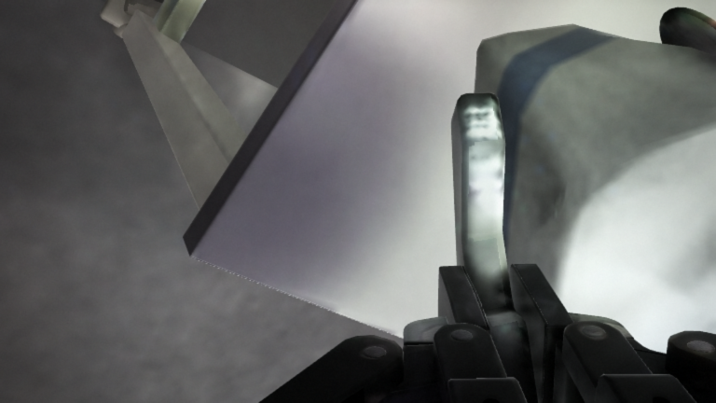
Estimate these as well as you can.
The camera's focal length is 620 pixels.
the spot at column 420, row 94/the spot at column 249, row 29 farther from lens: The spot at column 249, row 29.
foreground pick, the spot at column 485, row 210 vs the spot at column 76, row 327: The spot at column 485, row 210.
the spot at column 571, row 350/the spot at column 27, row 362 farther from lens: The spot at column 27, row 362.
